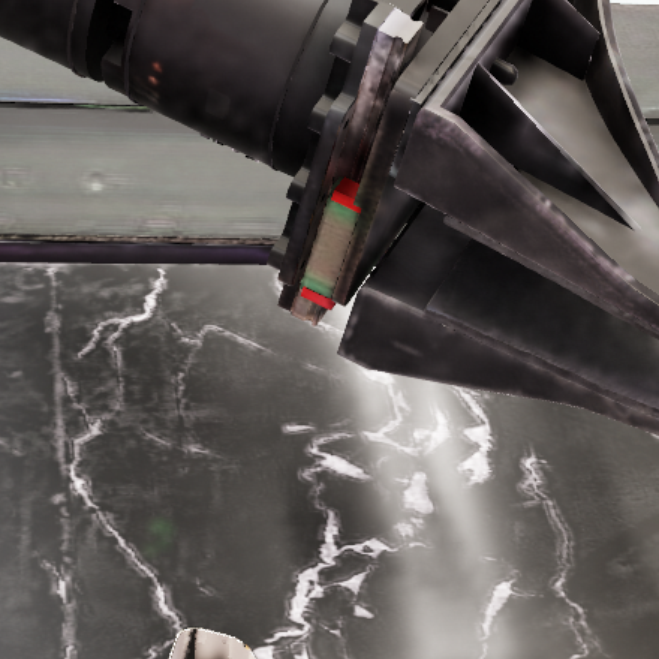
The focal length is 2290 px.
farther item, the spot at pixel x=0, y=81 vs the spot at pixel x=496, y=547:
the spot at pixel x=0, y=81
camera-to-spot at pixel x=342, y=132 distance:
47.1 cm
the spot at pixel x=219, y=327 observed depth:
59.9 cm
